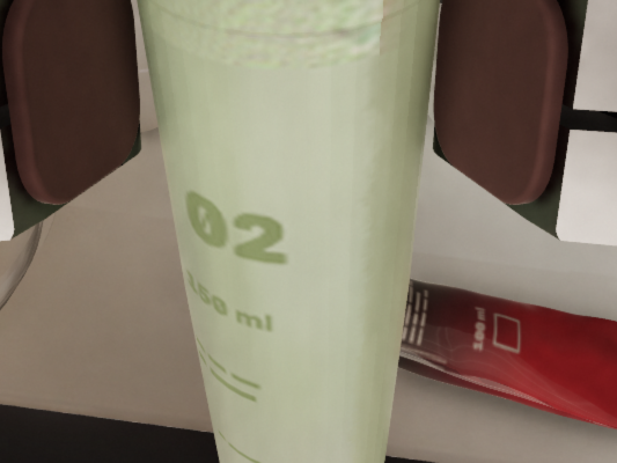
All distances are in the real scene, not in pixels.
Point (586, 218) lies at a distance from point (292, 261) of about 50 mm.
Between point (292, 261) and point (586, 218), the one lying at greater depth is point (292, 261).
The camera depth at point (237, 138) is 127 mm.
